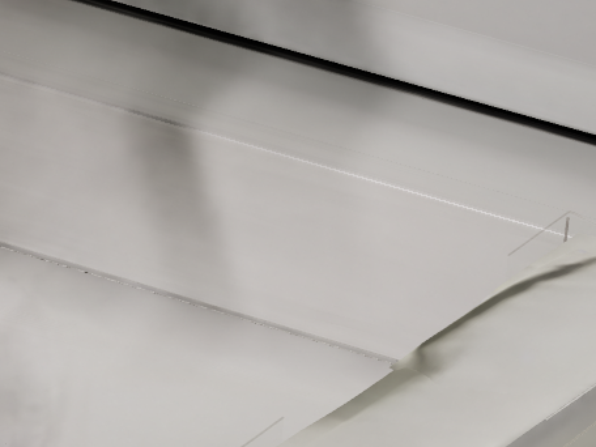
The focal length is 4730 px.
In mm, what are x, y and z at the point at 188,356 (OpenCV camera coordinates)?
(-54, 66, 2347)

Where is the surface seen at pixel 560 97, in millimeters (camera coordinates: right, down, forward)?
(129, -62, 2330)

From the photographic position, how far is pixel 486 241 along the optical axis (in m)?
2.29

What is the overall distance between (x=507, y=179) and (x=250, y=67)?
156 mm

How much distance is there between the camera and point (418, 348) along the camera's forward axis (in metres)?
2.06

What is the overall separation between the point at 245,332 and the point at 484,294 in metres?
0.13

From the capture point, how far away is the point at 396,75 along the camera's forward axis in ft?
7.76

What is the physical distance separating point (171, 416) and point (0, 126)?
0.18 m

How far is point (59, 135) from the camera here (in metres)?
2.37

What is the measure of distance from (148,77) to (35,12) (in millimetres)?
82

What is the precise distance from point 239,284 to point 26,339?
0.11m

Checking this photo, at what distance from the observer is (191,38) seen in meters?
2.40

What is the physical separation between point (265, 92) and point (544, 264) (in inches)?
11.33

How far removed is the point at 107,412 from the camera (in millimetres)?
2303

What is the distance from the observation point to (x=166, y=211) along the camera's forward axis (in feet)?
7.76

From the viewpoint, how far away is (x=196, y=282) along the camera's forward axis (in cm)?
238.0

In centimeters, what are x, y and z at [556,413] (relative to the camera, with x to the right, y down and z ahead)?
(11.0, 8.1, 201.0)

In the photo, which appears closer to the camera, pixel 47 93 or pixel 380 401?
pixel 380 401

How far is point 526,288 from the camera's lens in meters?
2.10
